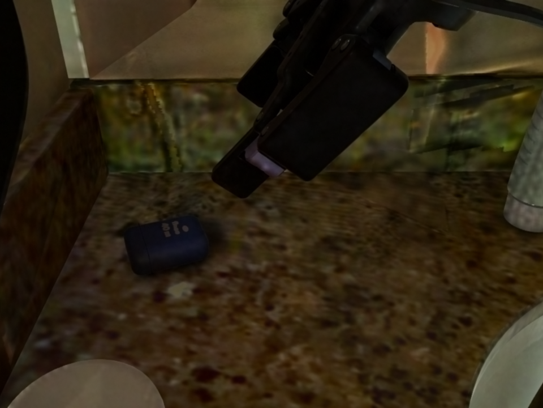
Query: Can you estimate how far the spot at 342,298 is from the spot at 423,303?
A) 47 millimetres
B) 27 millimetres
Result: A
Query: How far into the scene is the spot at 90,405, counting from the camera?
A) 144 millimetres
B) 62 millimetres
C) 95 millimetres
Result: C
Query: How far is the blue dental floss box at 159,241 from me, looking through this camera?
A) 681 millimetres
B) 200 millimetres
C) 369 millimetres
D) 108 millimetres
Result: C
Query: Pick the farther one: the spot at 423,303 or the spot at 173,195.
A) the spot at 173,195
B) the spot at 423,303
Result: A
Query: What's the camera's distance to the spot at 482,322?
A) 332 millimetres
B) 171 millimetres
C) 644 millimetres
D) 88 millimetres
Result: A
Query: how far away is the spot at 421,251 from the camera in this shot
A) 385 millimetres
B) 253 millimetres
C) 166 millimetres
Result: A
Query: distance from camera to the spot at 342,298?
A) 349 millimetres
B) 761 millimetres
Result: A
